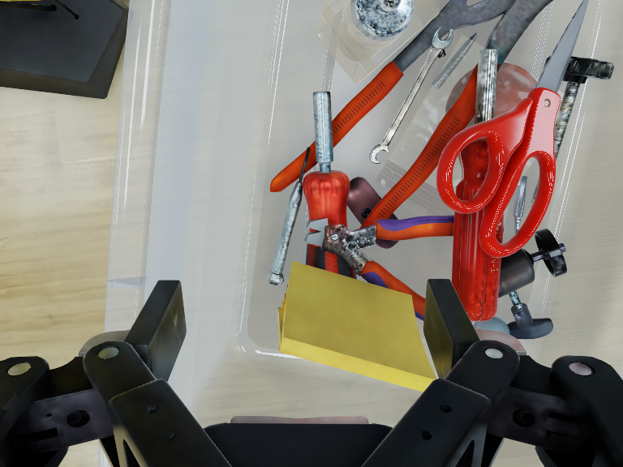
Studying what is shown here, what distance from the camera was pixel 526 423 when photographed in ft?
0.410

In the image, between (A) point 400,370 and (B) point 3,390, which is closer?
(B) point 3,390

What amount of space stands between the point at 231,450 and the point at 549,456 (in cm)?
7.7

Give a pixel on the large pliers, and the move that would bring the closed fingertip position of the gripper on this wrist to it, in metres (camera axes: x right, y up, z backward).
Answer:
[519, 21], offset (0.123, 0.143, -0.118)

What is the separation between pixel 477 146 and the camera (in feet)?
0.949

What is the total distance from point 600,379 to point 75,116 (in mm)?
314

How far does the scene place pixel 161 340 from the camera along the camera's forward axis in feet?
0.478

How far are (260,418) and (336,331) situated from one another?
150mm

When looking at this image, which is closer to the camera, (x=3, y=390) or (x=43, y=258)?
(x=3, y=390)

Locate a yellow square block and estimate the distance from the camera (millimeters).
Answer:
[358, 333], 263 millimeters

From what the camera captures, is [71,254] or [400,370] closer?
[400,370]

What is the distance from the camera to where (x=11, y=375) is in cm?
11.9

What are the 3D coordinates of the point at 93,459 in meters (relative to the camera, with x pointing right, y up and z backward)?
(-0.151, -0.157, -0.361)

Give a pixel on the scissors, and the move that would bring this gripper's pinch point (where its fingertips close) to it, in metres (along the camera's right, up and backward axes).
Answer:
[533, 128], offset (0.123, 0.077, -0.100)

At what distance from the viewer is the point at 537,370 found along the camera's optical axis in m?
0.128

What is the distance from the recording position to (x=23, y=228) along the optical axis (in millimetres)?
334

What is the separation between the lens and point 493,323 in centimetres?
33.0

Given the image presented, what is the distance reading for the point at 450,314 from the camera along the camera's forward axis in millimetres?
147

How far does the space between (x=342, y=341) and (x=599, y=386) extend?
14.5 centimetres

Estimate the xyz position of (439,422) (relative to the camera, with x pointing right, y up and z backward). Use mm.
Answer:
(24, -36, -99)
